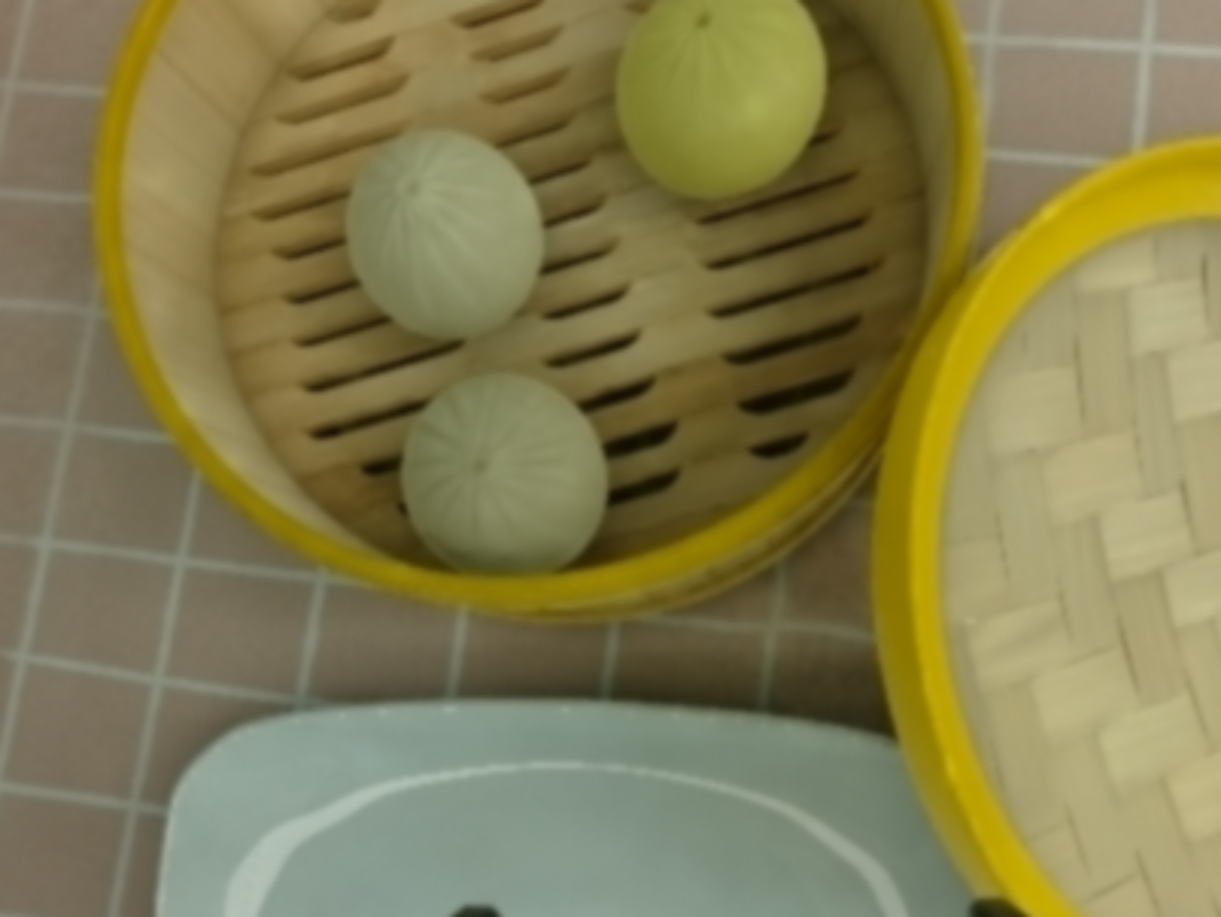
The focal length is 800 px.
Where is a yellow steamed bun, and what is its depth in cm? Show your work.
Location: (748, 37)
Opposite edges: (616, 85), (826, 85)
Size in the image = 826 - 616 = 210 px
Real size ≈ 5.4 cm
Depth = focal length × real size / size in the image = 800 × 5.4 / 210 = 20.6 cm
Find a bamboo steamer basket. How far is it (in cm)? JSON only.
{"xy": [195, 192], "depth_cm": 23.0}
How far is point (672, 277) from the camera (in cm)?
22.9
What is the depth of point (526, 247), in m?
0.21
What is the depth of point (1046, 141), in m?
0.25
